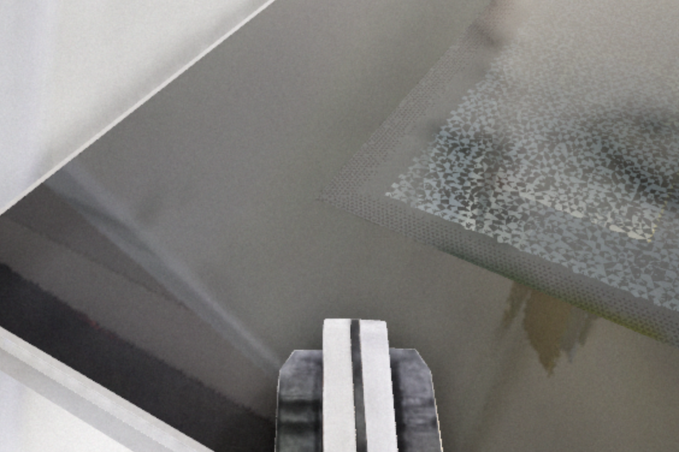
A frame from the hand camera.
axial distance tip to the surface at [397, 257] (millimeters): 34
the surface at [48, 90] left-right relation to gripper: left
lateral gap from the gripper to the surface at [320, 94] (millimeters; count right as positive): -6
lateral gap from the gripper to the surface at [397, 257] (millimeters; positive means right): 11
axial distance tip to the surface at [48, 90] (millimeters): 79
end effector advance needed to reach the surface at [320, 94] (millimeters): 94
